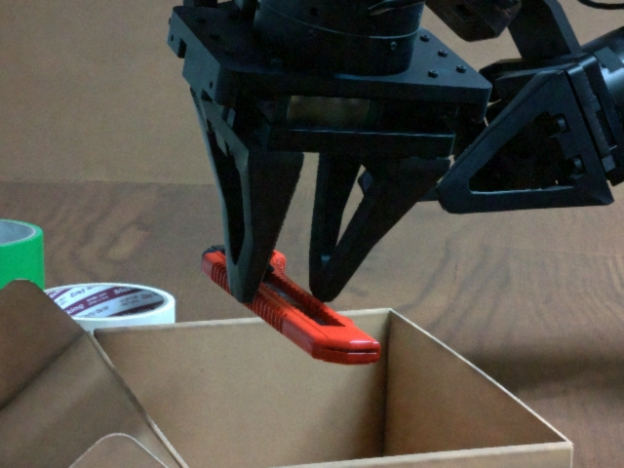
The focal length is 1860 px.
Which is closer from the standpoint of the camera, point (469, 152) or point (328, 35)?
point (328, 35)

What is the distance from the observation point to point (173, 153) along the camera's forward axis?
1.610 metres

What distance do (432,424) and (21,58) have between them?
912 mm

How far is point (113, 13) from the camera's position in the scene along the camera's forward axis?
5.214 feet

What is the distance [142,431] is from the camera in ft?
2.188

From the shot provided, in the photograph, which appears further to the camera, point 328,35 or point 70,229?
point 70,229

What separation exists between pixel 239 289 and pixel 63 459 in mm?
93

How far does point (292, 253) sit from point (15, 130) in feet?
1.215

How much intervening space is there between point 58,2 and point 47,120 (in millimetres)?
103

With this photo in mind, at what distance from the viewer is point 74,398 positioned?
2.410 ft

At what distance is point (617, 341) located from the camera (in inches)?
44.93

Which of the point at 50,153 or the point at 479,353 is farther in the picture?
the point at 50,153

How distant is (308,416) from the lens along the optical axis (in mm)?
817

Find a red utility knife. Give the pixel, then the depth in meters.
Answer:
(355, 346), 0.628 meters

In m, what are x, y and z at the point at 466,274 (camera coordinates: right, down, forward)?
(0.108, 0.028, 1.306)

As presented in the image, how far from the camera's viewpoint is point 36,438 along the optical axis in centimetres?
72.9

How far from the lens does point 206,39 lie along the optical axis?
63.6 centimetres

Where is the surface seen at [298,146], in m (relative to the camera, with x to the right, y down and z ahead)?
(-0.004, -0.030, 0.631)
